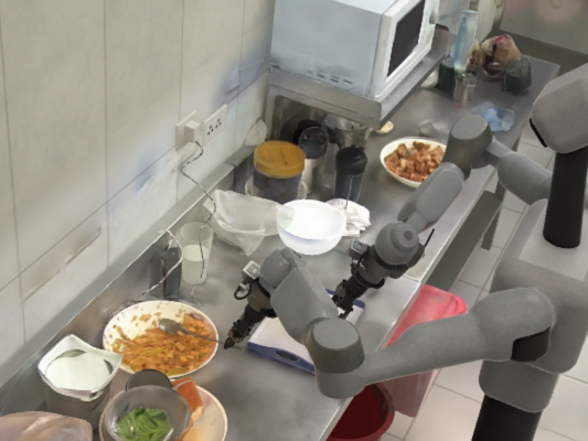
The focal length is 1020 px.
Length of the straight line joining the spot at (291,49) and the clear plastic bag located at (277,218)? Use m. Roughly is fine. 0.4
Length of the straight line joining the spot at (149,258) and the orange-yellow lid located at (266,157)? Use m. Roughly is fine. 0.5
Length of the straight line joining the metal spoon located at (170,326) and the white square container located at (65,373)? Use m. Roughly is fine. 0.3
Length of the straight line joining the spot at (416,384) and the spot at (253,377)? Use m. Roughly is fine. 0.8
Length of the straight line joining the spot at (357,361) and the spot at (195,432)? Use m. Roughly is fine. 0.5
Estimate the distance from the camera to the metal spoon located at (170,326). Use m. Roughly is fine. 2.4
